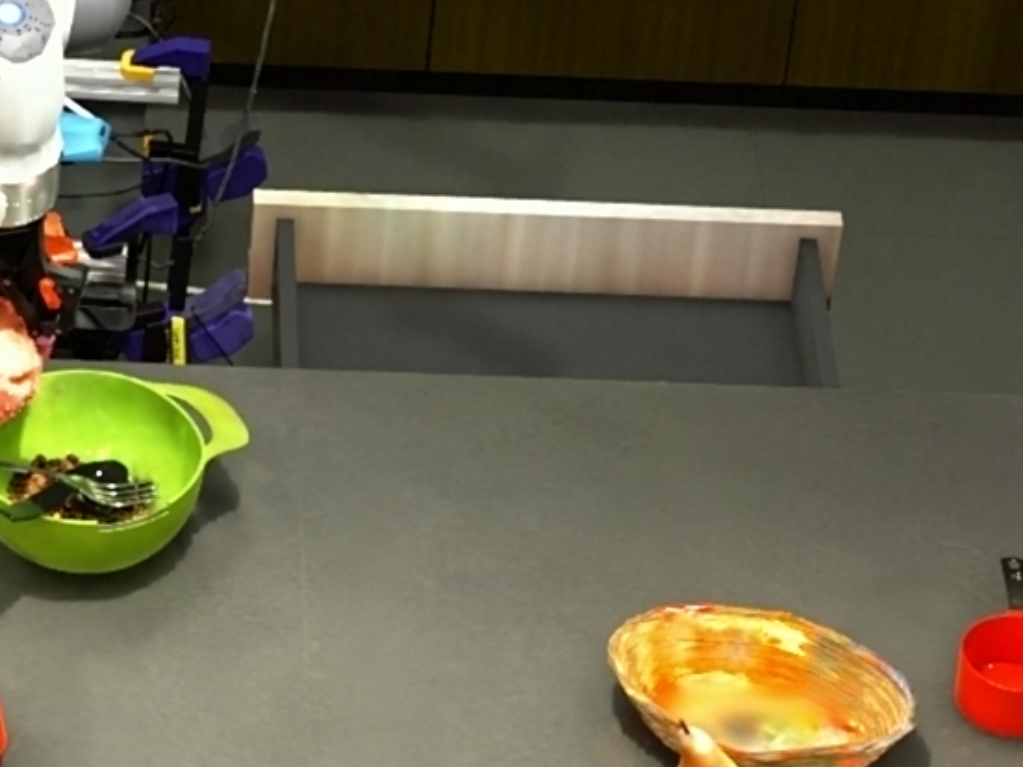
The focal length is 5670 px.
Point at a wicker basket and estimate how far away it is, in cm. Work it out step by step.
Position in the image: (775, 673)
Edge pixels: (619, 629), (883, 751)
Size in pixels = √((883 − 619)² + (751 − 629)²) = 291 px
True size ≈ 22.8 cm
Distance from the camera = focal length × true size ÷ size in pixels = 5670 × 22.8 ÷ 291 = 444.2 cm
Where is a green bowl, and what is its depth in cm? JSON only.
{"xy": [88, 399], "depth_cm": 449.1}
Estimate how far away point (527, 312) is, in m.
4.92
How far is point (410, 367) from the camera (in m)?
4.85
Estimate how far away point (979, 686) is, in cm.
430.3
